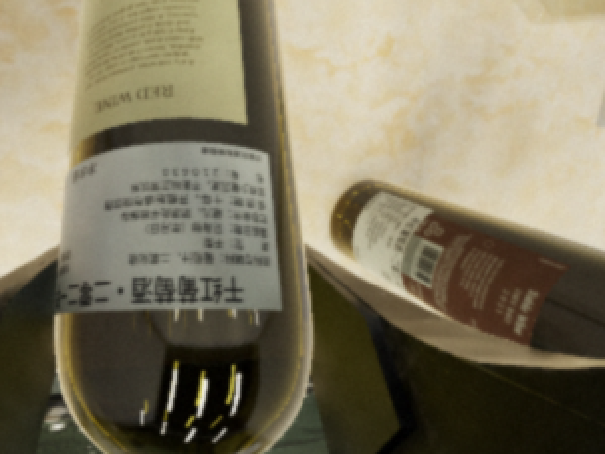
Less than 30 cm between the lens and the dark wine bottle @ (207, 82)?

Yes

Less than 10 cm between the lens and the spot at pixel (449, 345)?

Yes

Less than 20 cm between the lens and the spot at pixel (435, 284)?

No

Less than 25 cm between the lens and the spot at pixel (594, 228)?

No

